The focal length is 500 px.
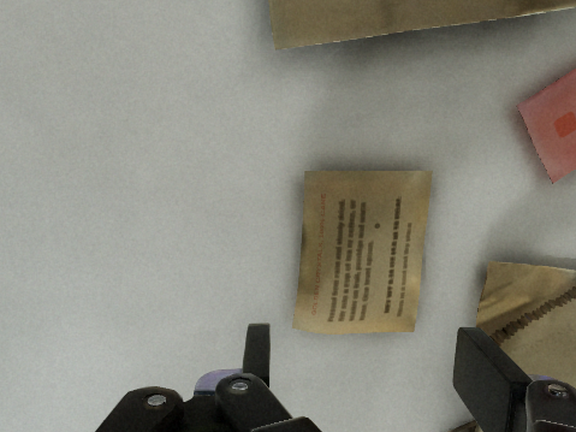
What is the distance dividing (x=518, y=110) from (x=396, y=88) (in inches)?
1.71

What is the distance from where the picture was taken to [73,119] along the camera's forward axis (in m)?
0.175

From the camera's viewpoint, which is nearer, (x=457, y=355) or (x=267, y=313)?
(x=457, y=355)

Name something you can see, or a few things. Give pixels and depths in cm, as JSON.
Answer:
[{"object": "brown sugar packet", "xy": [345, 288], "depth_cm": 18.4}]

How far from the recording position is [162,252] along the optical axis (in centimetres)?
18.6

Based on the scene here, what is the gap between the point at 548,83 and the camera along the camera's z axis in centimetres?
17.9

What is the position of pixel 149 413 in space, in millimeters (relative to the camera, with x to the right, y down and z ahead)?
(-29, 42, 103)

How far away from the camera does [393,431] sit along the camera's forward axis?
0.206 metres

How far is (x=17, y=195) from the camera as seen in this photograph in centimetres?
18.0

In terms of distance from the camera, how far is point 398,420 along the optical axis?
20.5 centimetres

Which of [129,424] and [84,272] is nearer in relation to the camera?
[129,424]

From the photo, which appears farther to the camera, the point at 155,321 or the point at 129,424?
the point at 155,321

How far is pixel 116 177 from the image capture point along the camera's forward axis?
0.180 m

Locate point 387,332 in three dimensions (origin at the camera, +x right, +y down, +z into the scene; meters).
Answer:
(0.039, 0.047, 0.196)

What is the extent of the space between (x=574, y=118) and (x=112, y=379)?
19.9 centimetres

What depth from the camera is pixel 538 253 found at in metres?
0.192

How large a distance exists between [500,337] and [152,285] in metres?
0.135

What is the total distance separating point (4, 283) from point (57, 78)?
0.262ft
